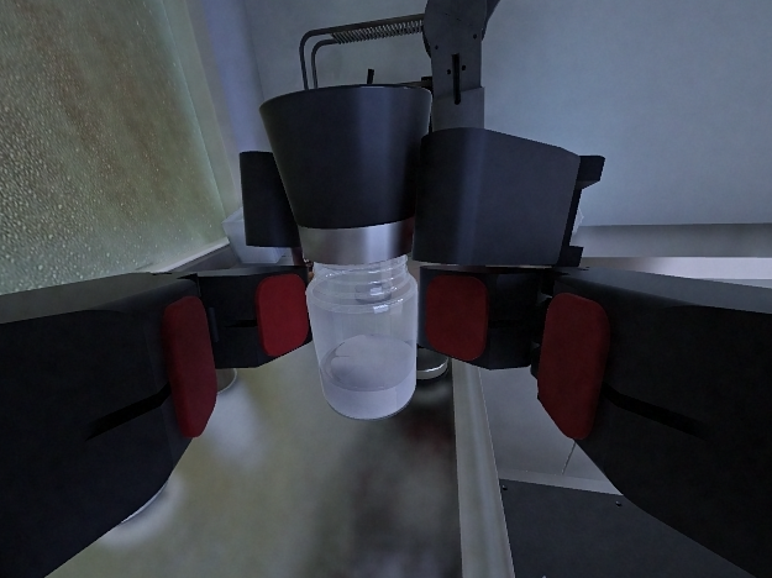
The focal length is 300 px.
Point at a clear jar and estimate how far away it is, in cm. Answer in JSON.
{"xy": [362, 308], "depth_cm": 11.9}
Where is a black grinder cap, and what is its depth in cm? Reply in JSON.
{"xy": [330, 194], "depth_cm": 9.8}
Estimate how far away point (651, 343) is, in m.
0.054
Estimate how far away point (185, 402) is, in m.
0.068
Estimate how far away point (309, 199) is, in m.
0.102
